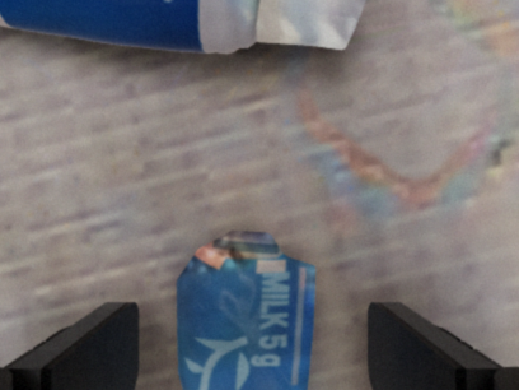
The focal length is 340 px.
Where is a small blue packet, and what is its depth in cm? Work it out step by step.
Position in the image: (248, 351)
Endpoints: (176, 314), (313, 314)
Apparent span = 313 − 176 = 137 px
Real span ≈ 4.0 cm
Distance = focal length × real span ÷ apparent span = 340 × 4.0 ÷ 137 = 9.9 cm
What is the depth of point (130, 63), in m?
0.102
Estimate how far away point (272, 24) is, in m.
0.080
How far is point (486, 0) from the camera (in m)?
0.101
